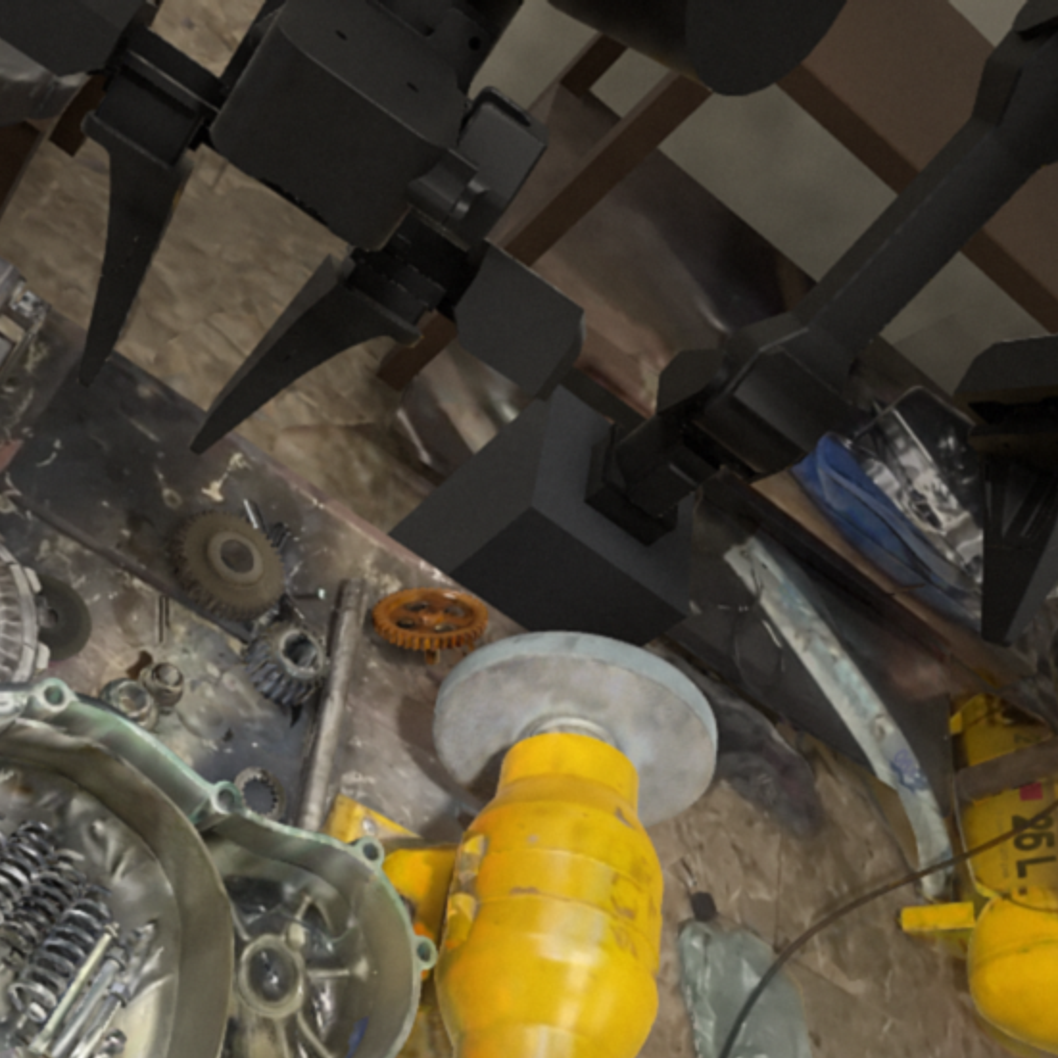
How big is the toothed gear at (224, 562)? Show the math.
Actual size: about 6.0 cm
Edge pixels: (184, 522), (270, 608)
Size in pixels = sqrt((270 - 184)^2 + (608 - 522)^2) = 122 px
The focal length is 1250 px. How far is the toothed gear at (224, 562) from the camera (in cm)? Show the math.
Distance from the camera = focal length * actual size / size in pixels = 1250 * 6.0 / 122 = 61.5 cm
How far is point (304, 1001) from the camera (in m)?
0.438
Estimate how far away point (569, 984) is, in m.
0.450
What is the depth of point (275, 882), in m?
0.454
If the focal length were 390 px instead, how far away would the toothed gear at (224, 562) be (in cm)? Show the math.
Distance from the camera = focal length * actual size / size in pixels = 390 * 6.0 / 122 = 19.2 cm
